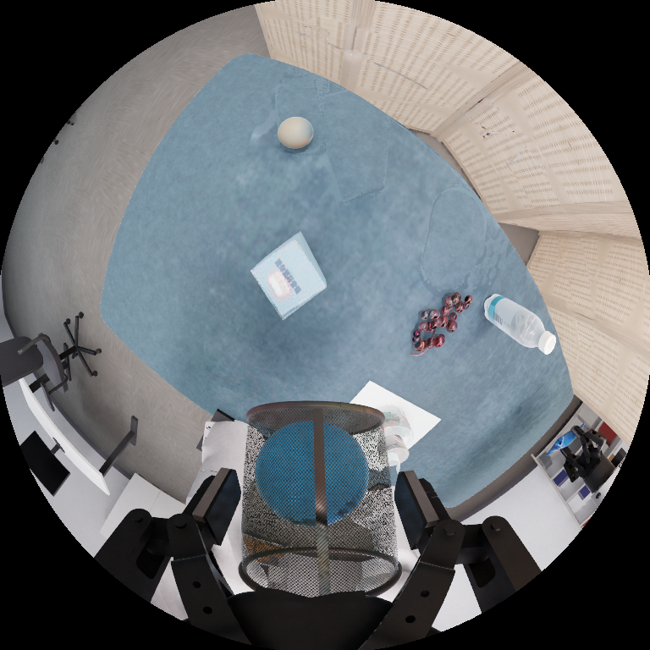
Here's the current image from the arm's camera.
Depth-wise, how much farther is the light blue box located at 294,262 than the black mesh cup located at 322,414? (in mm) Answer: 173 millimetres more distance.
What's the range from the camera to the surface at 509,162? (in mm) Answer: Approximately 534 millimetres.
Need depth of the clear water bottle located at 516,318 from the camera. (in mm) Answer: 265 millimetres or so.
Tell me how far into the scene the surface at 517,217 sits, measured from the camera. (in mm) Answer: Estimated at 717 millimetres.
